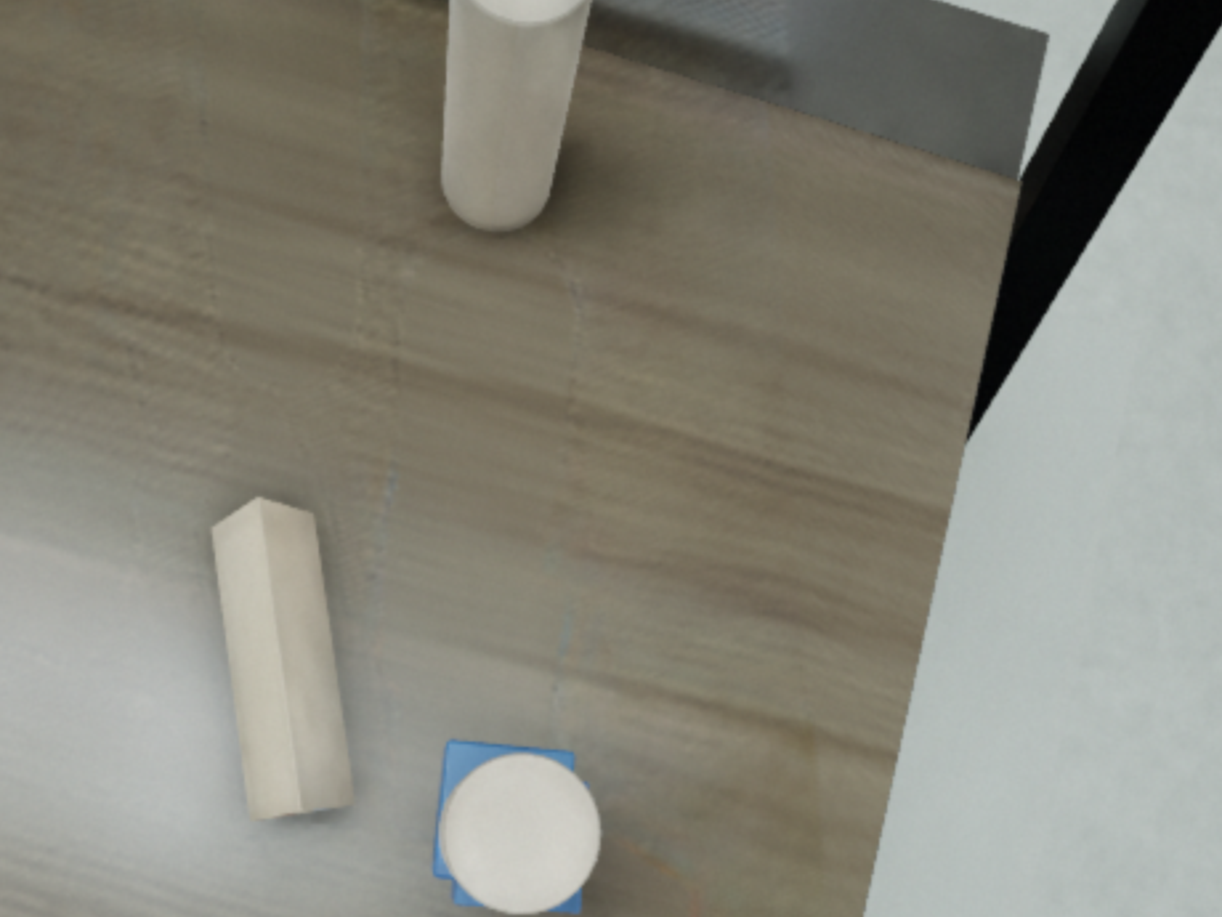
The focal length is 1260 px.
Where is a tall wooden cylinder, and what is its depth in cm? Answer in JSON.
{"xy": [527, 78], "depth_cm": 27.2}
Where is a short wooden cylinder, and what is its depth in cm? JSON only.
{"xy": [524, 857], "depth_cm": 22.9}
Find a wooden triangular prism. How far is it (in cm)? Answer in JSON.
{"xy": [277, 689], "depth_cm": 29.8}
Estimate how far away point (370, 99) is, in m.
0.346
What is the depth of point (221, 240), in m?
0.336
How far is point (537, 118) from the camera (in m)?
0.289
